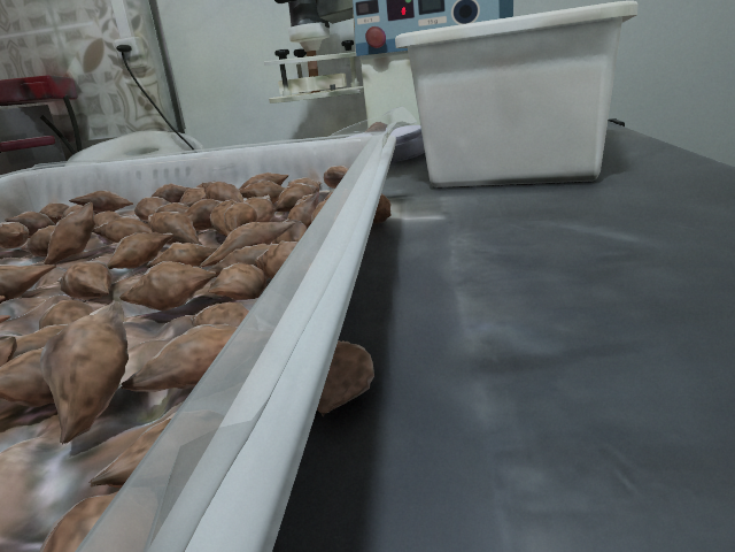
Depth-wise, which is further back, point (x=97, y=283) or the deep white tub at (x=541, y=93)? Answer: The deep white tub at (x=541, y=93).
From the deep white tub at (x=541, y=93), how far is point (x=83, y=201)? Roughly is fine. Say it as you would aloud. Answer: Forty-five centimetres.
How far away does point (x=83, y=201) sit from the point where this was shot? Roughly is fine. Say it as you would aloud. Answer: Fifty centimetres.
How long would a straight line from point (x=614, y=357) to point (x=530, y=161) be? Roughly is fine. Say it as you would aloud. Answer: Thirty-five centimetres.
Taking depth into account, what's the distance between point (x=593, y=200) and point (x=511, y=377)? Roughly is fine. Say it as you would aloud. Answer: Thirty-one centimetres.
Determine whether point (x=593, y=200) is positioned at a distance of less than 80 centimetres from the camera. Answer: Yes.
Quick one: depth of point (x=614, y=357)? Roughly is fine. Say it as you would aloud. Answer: Twenty-three centimetres.
